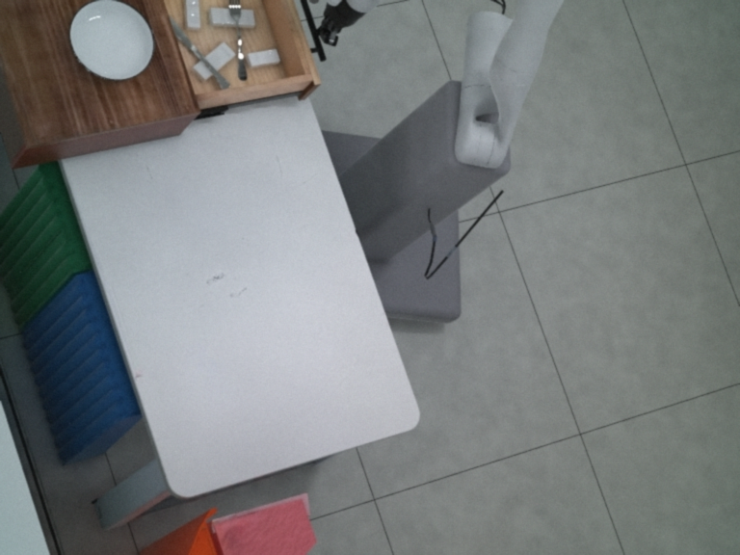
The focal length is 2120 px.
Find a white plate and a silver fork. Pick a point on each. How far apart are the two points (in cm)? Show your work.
White plate: pixel (124, 44), depth ≈ 431.6 cm
Silver fork: pixel (241, 68), depth ≈ 452.5 cm
Offset in the image plane ≈ 22.6 cm
Depth offset = 452.5 - 431.6 = 20.9 cm
Straight-line distance = √(offset in the image plane² + depth offset²) = √(22.6² + 20.9²) = 30.8 cm
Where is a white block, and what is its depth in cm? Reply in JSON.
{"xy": [220, 53], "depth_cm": 450.3}
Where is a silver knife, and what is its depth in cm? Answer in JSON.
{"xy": [177, 30], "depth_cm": 448.7}
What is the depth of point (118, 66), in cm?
429.6
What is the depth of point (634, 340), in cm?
538.7
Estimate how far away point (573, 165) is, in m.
5.47
